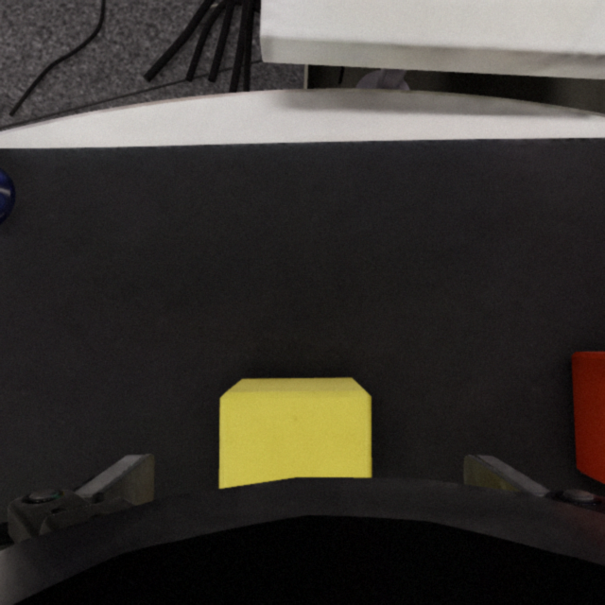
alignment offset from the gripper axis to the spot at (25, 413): 11.9 centimetres to the left; 0.9 centimetres up
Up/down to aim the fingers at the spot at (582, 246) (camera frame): Up
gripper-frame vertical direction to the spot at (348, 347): Up
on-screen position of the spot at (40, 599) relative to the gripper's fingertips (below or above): Below
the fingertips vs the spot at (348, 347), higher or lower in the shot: Lower
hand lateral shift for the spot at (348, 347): 1.8 centimetres to the right
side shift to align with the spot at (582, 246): 12.0 centimetres to the right
